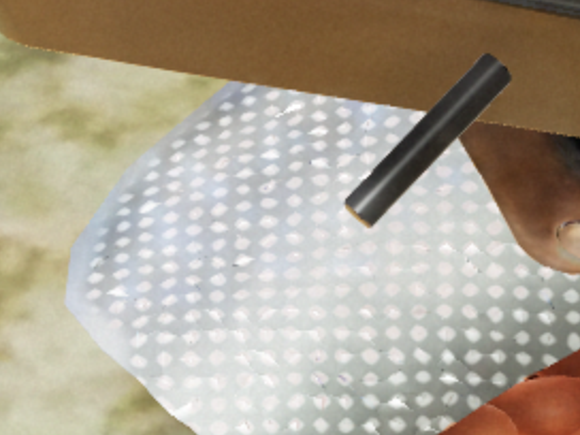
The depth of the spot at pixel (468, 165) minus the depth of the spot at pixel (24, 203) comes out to -101 mm.
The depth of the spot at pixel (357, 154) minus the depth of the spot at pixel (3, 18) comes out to 215 mm.
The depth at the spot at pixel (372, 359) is 464 mm.
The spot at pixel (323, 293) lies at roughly 470 mm from the camera.
